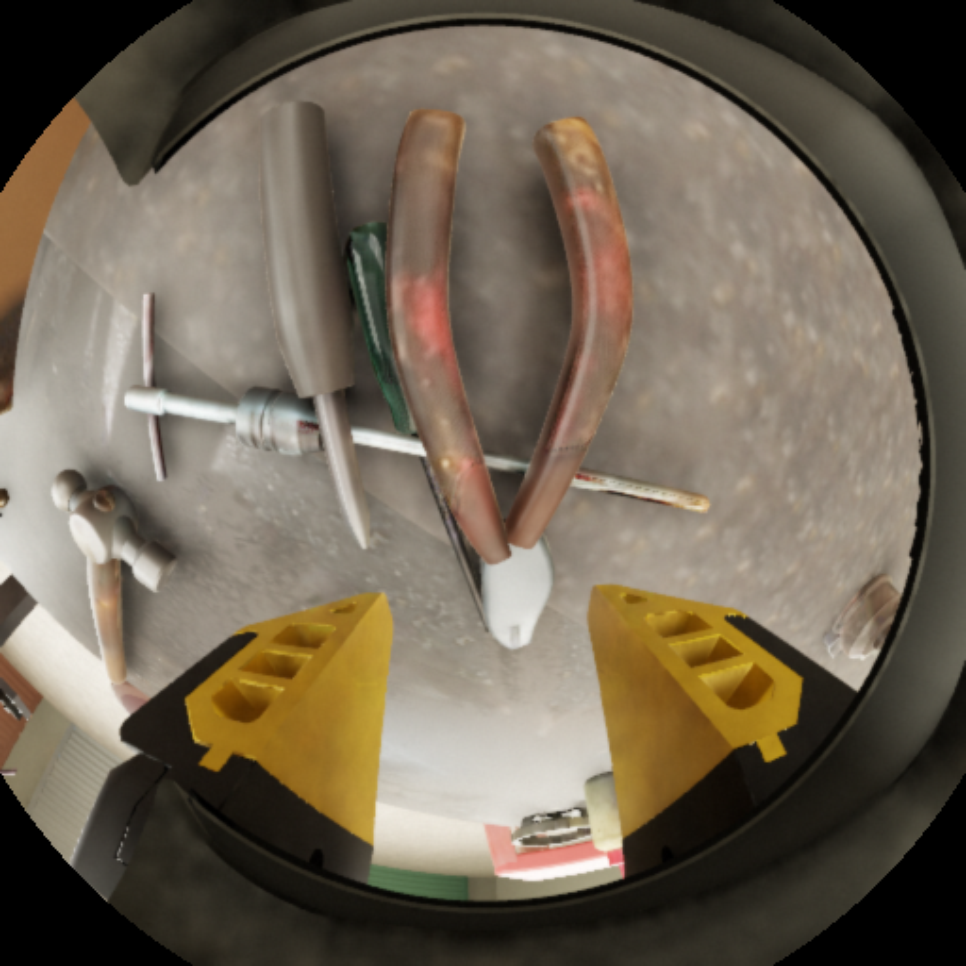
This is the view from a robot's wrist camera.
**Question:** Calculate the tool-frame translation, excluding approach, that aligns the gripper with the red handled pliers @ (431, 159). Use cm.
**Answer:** 1 left; 11 up

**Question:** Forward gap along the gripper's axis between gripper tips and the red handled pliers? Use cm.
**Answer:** 3

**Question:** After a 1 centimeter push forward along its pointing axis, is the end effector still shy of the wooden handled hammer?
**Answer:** yes

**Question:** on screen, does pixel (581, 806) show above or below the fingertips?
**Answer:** below

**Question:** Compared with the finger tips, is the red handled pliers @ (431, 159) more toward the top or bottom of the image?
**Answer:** top

